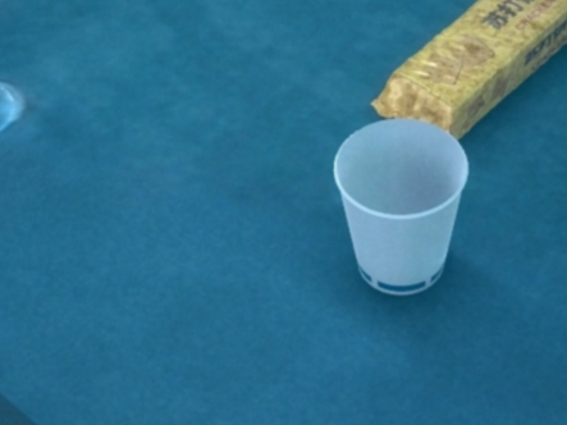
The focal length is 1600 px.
Could you check which is nearer to the camera, the spot at pixel [141, 44] or the spot at pixel [206, 309]? Answer: the spot at pixel [206, 309]
How far are the gold cookie pack @ [529, 13] and the white cup @ [402, 201] from each other? Answer: approximately 187 mm
Would you say the white cup @ [402, 201] lies more than 2000 mm from where the camera is? (yes/no) Answer: no
Distance from camera to the gold cookie pack @ [529, 13]: does it exceed 700 mm? (yes/no) Answer: yes
Need depth of the spot at pixel [145, 324] from the camera. Answer: approximately 1015 mm
Can you estimate how far the spot at pixel [452, 401] is from the spot at pixel [141, 44]? Answer: approximately 383 mm
From where this photo was taken, how far away is the spot at pixel [366, 201]? Answer: approximately 1027 mm
